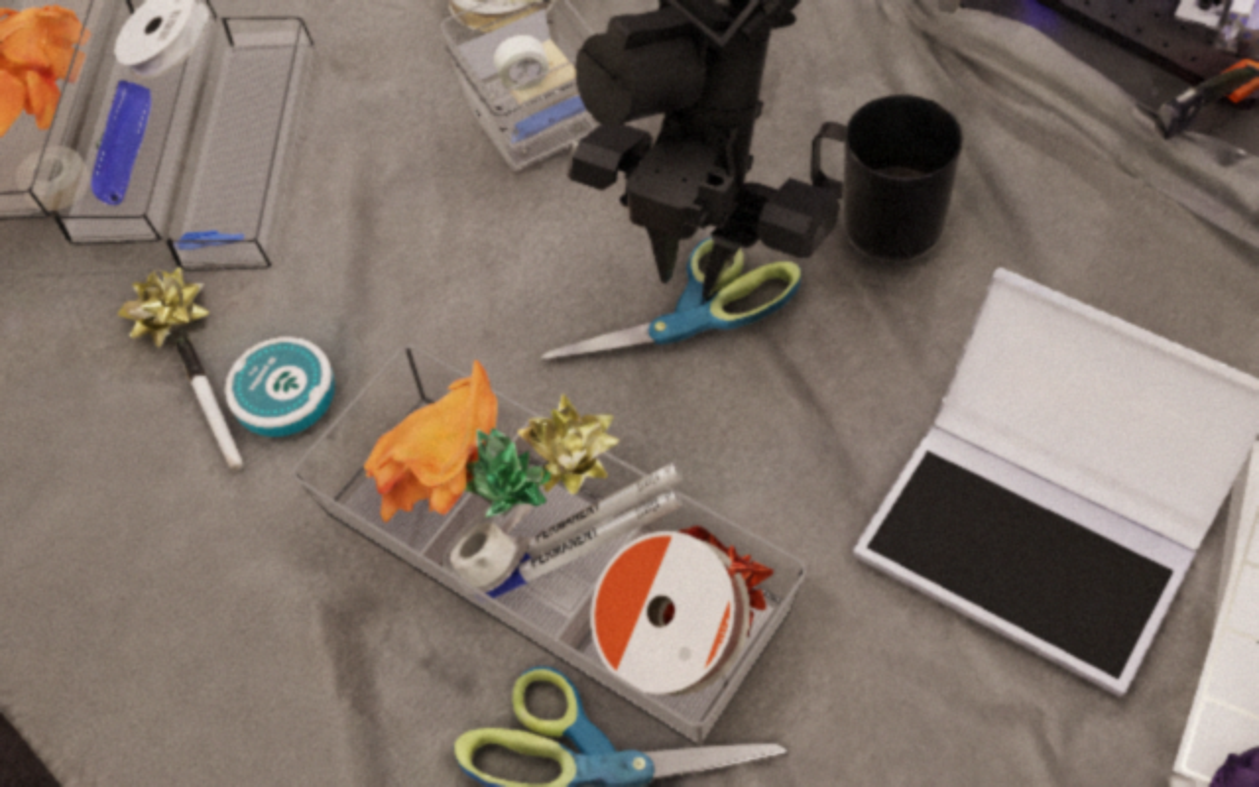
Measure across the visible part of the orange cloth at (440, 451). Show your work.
Physical span ~ 10.7 cm
Endpoints: (381, 500), (497, 406)
Span in pixels = sqrt((497 - 381)**2 + (500 - 406)**2) = 149 px
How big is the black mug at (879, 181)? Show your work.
Physical span ~ 11.9 cm
Endpoints: (864, 253), (898, 94)
Span in pixels = sqrt((898 - 864)**2 + (253 - 94)**2) = 163 px
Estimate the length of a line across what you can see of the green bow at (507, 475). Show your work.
Physical span ~ 5.3 cm
Endpoints: (466, 467), (544, 483)
Span in pixels = sqrt((544 - 466)**2 + (483 - 467)**2) = 80 px
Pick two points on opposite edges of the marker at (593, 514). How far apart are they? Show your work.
Physical span ~ 11.8 cm
Endpoints: (527, 550), (680, 469)
Span in pixels = sqrt((680 - 527)**2 + (550 - 469)**2) = 173 px
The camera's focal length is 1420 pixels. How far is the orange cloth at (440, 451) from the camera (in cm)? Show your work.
Depth = focal length * physical span / span in pixels = 1420 * 10.7 / 149 = 102.0 cm
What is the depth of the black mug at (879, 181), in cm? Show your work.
Depth = focal length * physical span / span in pixels = 1420 * 11.9 / 163 = 103.7 cm
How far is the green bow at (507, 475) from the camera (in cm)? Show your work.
Depth = focal length * physical span / span in pixels = 1420 * 5.3 / 80 = 94.1 cm
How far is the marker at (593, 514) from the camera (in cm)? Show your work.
Depth = focal length * physical span / span in pixels = 1420 * 11.8 / 173 = 96.9 cm
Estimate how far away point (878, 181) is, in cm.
100.3
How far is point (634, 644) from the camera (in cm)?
87.9
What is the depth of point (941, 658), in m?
0.911
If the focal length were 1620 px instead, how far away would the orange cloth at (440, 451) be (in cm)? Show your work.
Depth = focal length * physical span / span in pixels = 1620 * 10.7 / 149 = 116.3 cm
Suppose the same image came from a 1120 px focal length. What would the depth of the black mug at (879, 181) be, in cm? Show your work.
Depth = focal length * physical span / span in pixels = 1120 * 11.9 / 163 = 81.8 cm
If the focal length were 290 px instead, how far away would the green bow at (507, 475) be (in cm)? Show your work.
Depth = focal length * physical span / span in pixels = 290 * 5.3 / 80 = 19.2 cm
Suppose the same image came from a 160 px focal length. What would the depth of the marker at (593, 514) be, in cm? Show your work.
Depth = focal length * physical span / span in pixels = 160 * 11.8 / 173 = 10.9 cm
